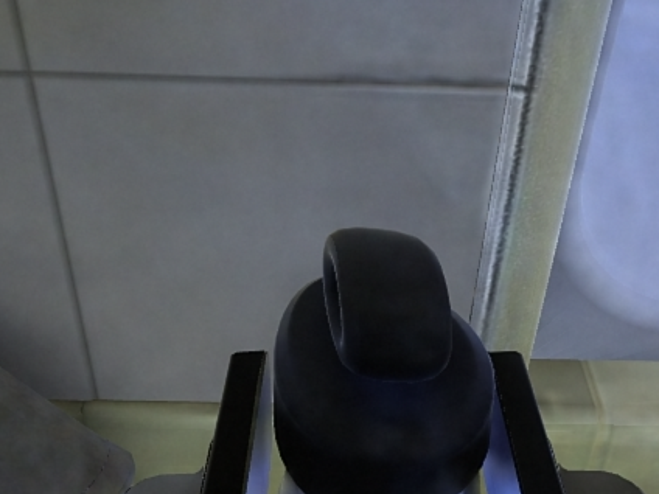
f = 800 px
Question: How far is the surface at column 603, row 70 from the small cap near column 421, row 421?
Answer: ~12.3 cm

Question: How far is the surface at column 8, row 376 from the surface at column 128, row 278?
Answer: ~4.0 cm

Question: How far is the surface at column 423, row 274 from the surface at column 313, row 477?
Answer: ~3.8 cm

Question: How far is the surface at column 527, row 253 from the surface at column 302, row 278?
Answer: ~6.0 cm

Question: What is the depth value of the small cap near column 421, row 421?
Answer: ~12.2 cm

Question: Say which is nearer to the lens: the surface at column 423, row 274 or the surface at column 8, row 376.
Answer: the surface at column 423, row 274

Question: For this photo, is the surface at column 302, row 278 or the surface at column 313, row 477 closer to the camera?
Answer: the surface at column 313, row 477

